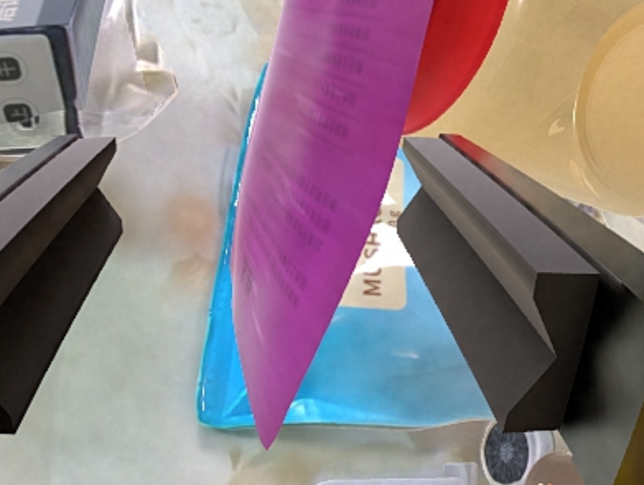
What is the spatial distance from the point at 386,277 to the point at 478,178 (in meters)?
0.35

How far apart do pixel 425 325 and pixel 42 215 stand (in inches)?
14.67

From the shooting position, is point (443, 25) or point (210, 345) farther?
point (210, 345)

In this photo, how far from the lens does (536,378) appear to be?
0.07m

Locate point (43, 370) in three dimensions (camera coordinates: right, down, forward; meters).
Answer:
(-0.036, 0.016, 0.076)

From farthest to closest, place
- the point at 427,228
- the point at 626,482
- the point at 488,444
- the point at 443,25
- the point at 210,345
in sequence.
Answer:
the point at 488,444
the point at 210,345
the point at 443,25
the point at 427,228
the point at 626,482

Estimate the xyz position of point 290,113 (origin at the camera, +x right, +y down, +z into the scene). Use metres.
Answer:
(-0.012, -0.049, 0.241)

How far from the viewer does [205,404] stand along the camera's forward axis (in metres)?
0.42

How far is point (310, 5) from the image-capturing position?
0.23m

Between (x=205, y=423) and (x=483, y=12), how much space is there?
0.32 meters

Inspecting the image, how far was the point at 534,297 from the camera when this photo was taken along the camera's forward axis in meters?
0.06

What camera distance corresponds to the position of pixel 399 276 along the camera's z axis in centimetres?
44.8

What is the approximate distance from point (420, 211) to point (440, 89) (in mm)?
107

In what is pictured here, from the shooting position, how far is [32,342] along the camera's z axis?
7.5 cm

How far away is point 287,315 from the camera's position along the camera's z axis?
0.21 meters

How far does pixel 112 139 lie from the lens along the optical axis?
0.12 meters

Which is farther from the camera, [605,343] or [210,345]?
[210,345]
